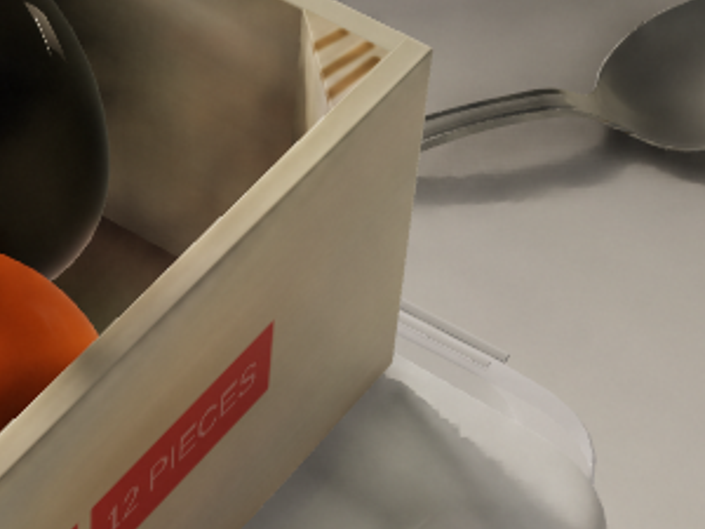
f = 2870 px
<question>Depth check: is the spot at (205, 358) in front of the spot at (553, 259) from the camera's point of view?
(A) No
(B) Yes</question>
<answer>(B)</answer>
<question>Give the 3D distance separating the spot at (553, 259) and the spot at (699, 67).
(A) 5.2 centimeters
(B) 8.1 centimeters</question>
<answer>(B)</answer>
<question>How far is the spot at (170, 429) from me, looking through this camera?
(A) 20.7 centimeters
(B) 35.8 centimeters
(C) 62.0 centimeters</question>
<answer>(B)</answer>
